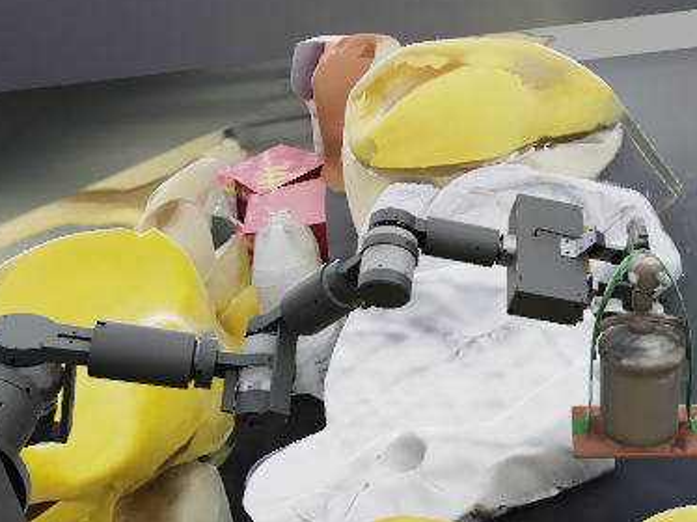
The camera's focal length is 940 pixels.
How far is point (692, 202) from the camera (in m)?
2.10
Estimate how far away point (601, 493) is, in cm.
134.3
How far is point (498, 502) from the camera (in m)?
1.28
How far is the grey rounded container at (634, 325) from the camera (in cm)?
109.6
